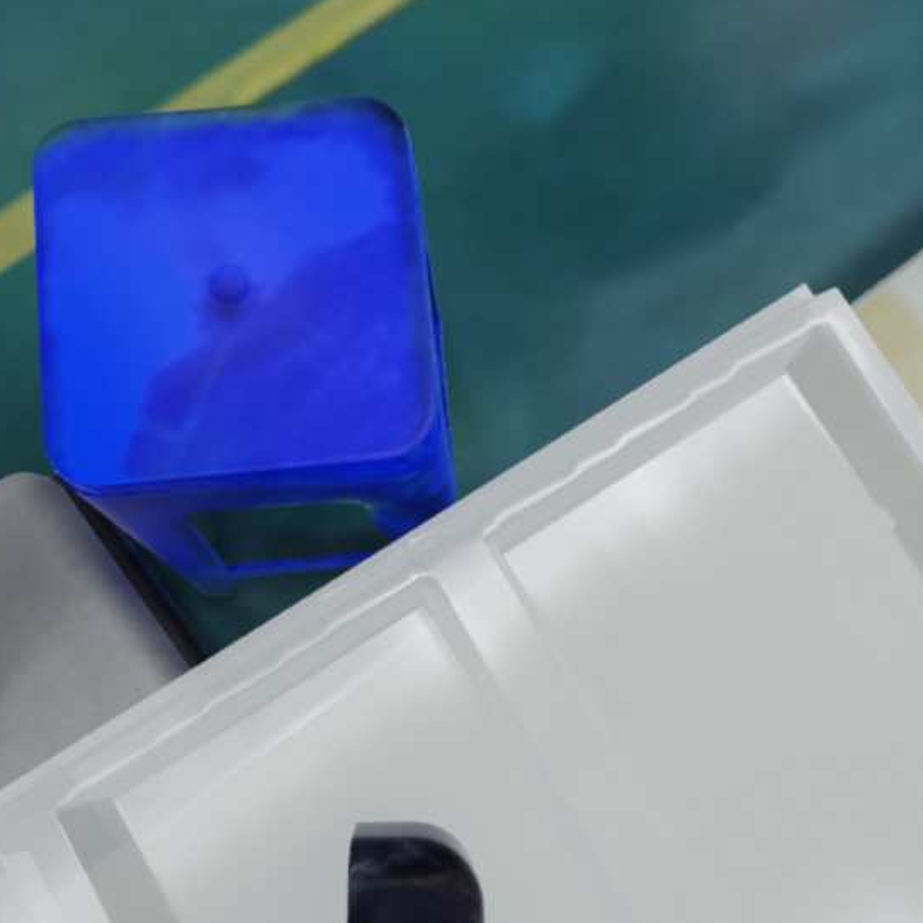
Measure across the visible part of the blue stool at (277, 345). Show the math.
Physical size ≈ 26.3 cm
Edges: (40, 367), (441, 330)
Apparent size = sqrt((441 - 40)^2 + (367 - 330)^2) = 403 px
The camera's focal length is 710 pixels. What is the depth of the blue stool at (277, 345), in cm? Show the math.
Distance = focal length * physical size / apparent size = 710 * 26.3 / 403 = 46.3 cm
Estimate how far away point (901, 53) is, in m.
1.013
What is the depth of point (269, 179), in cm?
47.4
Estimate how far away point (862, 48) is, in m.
1.013
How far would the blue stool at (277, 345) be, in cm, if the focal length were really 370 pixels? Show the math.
Distance = focal length * physical size / apparent size = 370 * 26.3 / 403 = 24.1 cm
